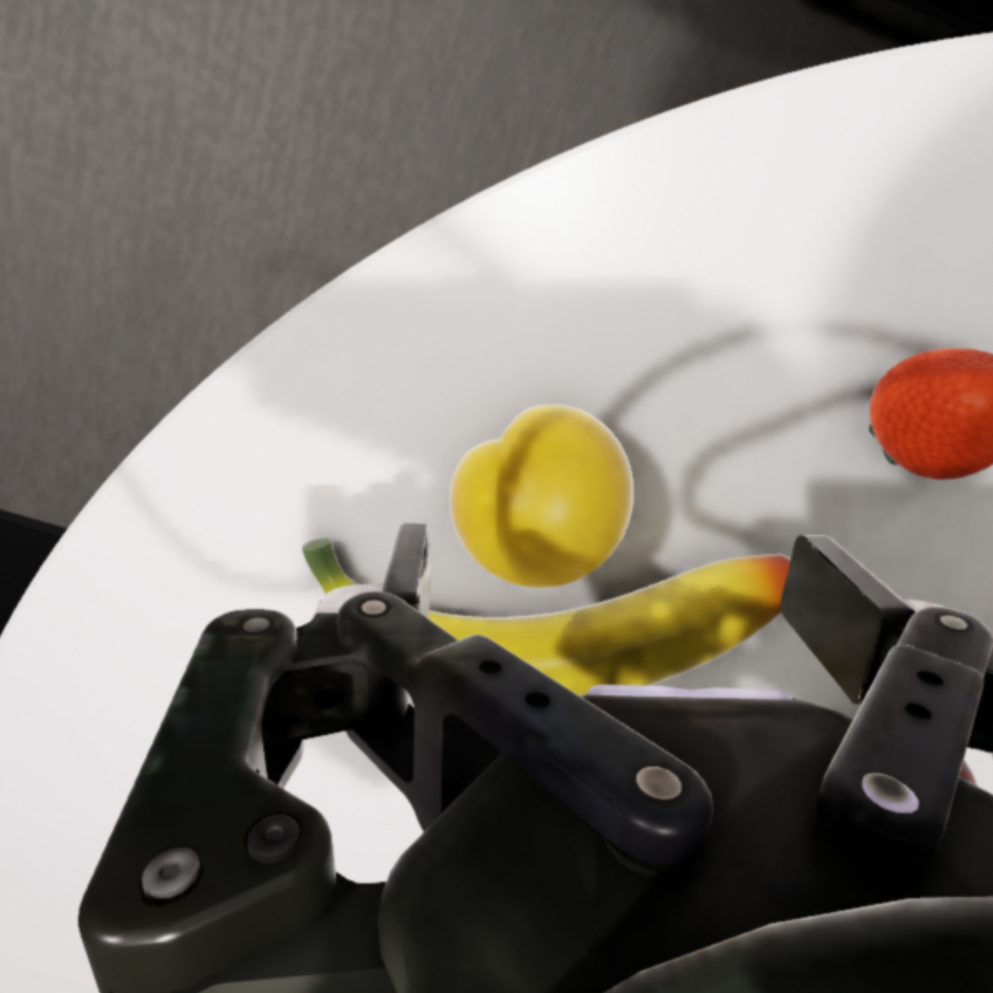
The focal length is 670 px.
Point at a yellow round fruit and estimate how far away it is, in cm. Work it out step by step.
Position in the image: (554, 494)
Opposite edges: (469, 555), (621, 445)
Apparent size = √((621 - 469)² + (555 - 445)²) = 188 px
Actual size ≈ 6.0 cm
Depth = focal length · actual size / apparent size = 670 · 6.0 / 188 = 21.4 cm
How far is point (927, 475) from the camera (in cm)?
22.0
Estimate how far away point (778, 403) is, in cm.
24.3
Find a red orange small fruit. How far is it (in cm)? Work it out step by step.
Position in the image: (959, 427)
Opposite edges: (950, 348), (950, 479)
Apparent size = 479 - 348 = 131 px
Actual size ≈ 4.2 cm
Depth = focal length · actual size / apparent size = 670 · 4.2 / 131 = 21.5 cm
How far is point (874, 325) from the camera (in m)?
0.233
